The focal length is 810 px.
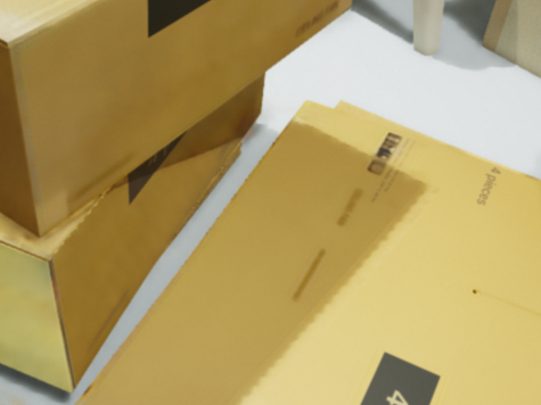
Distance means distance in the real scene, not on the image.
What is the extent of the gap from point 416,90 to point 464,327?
1.786ft

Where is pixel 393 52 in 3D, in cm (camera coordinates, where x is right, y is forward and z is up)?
(22.5, 147.7, 27.3)

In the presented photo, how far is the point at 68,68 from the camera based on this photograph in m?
0.64

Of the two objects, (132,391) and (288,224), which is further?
(288,224)

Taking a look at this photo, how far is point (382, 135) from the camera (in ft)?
4.03

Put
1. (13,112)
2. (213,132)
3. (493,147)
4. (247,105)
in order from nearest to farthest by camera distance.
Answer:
(13,112) → (213,132) → (247,105) → (493,147)

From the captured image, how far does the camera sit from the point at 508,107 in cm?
138.8

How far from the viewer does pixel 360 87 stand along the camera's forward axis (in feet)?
4.56

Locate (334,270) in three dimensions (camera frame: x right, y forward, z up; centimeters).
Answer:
(8.1, 102.4, -8.6)

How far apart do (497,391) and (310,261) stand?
0.902ft

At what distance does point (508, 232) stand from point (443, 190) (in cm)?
10.9

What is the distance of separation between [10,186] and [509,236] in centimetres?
68.7

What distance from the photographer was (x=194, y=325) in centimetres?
93.9

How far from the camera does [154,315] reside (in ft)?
3.10

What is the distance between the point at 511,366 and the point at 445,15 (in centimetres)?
86.0

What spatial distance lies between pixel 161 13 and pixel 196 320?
1.270ft

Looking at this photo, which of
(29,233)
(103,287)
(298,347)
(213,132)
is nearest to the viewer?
(29,233)

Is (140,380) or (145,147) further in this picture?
(140,380)

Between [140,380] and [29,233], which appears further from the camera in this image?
[140,380]

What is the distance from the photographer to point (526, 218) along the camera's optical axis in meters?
1.13

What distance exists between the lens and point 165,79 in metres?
0.76

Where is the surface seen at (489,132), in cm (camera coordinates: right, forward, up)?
(36.0, 133.2, 11.5)

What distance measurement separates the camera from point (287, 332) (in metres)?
0.94
